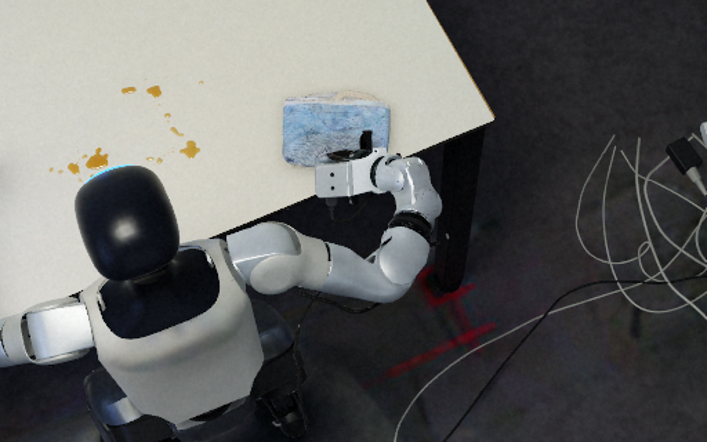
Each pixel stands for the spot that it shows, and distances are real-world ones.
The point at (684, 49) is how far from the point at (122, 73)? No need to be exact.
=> It's about 1.5 metres.
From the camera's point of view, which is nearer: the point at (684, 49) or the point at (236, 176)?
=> It's the point at (236, 176).
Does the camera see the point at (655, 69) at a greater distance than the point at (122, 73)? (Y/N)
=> Y
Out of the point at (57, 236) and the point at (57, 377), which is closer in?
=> That would be the point at (57, 236).
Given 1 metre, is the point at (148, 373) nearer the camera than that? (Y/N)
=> N
